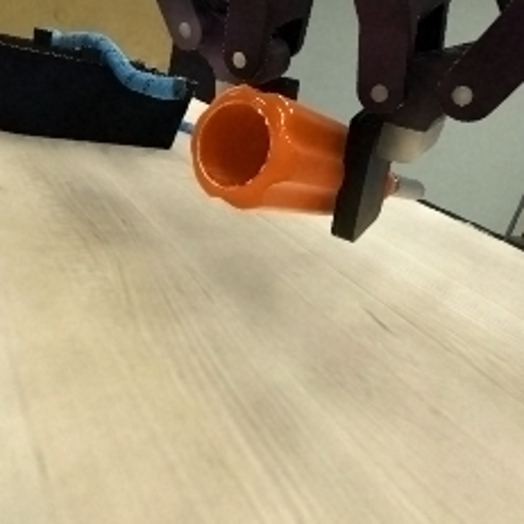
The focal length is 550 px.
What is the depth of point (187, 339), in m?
0.184
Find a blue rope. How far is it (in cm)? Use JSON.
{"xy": [134, 75], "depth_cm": 35.0}
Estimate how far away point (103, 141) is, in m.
0.427
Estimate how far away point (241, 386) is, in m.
0.165
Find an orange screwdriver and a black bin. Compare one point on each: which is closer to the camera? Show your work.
Orange screwdriver: at (284, 146), depth ≈ 12.2 cm
Black bin: at (80, 96), depth ≈ 39.6 cm
Depths: 12.2 < 39.6
Closer to the camera: orange screwdriver
